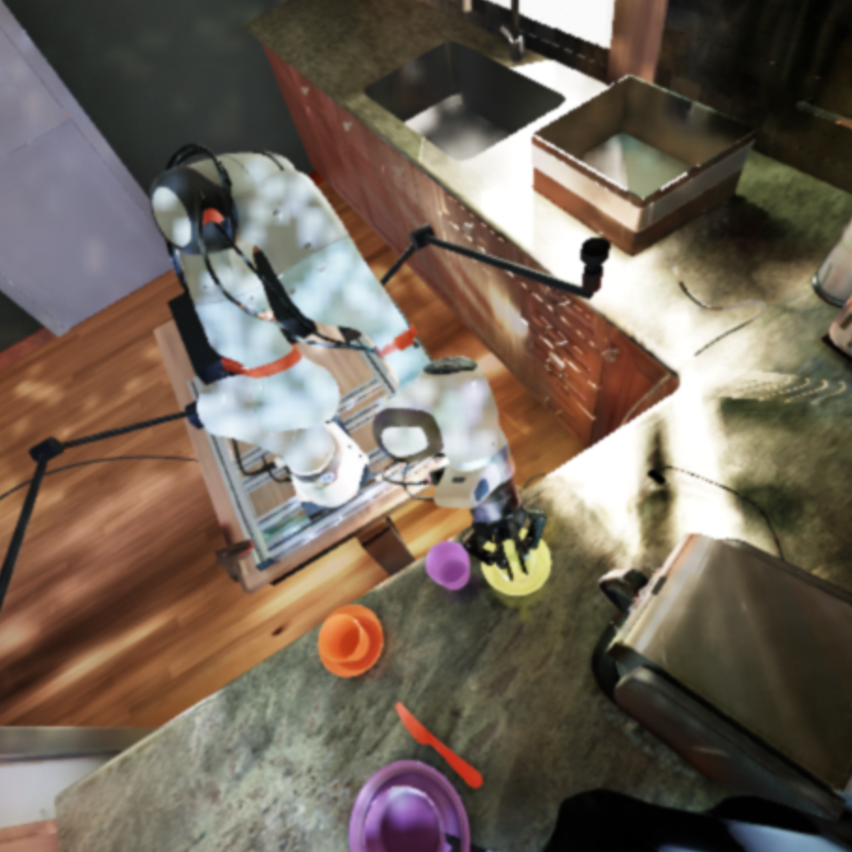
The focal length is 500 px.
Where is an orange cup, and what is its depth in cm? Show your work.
Pixel: (351, 639)
Opposite edges: (318, 637), (368, 637)
Apparent size = 368 − 318 = 50 px
Physical size ≈ 8.8 cm
Depth = focal length × physical size / apparent size = 500 × 8.8 / 50 = 88.0 cm
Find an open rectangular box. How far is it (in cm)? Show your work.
Pixel: (691, 154)
Opposite edges: (540, 127), (720, 203)
Apparent size = √((720 − 540)² + (203 − 127)²) = 195 px
Physical size ≈ 48.5 cm
Depth = focal length × physical size / apparent size = 500 × 48.5 / 195 = 124.4 cm
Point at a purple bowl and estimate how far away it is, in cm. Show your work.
Pixel: (407, 837)
Opposite edges: (363, 837), (443, 837)
Apparent size = 443 − 363 = 80 px
Physical size ≈ 12.0 cm
Depth = focal length × physical size / apparent size = 500 × 12.0 / 80 = 75.0 cm
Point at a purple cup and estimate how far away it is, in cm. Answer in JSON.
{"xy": [452, 570], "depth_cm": 94.2}
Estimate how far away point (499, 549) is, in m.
0.75
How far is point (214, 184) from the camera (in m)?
0.61
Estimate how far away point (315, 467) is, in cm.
101.6
